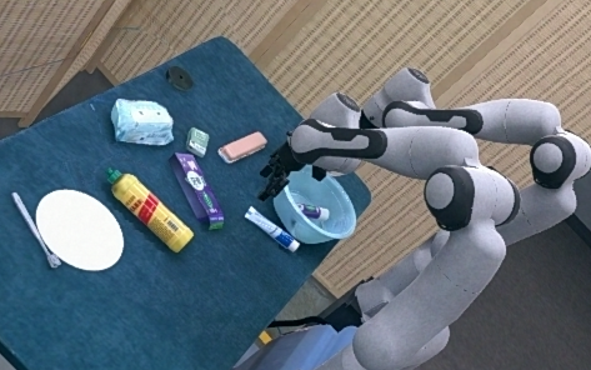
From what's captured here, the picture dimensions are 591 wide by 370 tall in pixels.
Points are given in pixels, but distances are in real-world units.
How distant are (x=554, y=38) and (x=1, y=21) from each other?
5.606ft

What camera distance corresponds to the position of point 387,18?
2884 millimetres

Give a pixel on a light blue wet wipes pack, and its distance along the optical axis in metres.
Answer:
(154,125), 2.130 metres

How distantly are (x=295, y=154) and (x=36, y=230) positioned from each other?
1.851 ft

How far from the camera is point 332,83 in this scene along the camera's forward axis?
3056 mm

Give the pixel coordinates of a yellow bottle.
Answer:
[159, 214]

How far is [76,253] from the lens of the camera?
179.8cm

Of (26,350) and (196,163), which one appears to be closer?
(26,350)

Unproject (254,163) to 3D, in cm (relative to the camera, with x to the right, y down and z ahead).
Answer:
(-11.6, -6.1, 242.1)

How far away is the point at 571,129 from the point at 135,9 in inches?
64.37

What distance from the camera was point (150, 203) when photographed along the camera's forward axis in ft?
6.408

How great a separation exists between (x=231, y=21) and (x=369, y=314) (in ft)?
4.229

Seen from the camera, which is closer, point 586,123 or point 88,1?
point 88,1

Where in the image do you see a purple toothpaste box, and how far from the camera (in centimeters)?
(210, 209), 211.5 centimeters

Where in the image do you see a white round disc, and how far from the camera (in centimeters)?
(60, 224), 181.7 centimeters

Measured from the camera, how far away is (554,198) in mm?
1993

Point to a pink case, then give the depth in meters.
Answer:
(243, 146), 2.385 meters

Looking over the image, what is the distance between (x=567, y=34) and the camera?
274.6 centimetres

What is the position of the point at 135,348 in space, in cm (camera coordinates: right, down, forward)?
(-32.4, 33.0, 175.6)

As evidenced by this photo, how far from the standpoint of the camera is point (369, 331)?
1.660 m

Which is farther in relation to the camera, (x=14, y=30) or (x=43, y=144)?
(x=14, y=30)

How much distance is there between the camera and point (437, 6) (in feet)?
9.252
